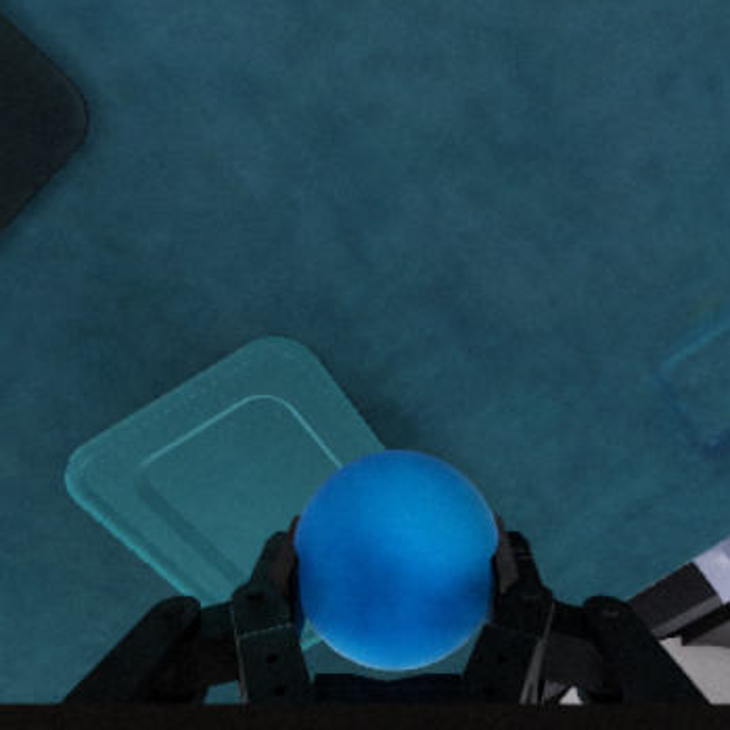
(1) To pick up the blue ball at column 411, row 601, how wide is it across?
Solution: 5.2 centimetres.
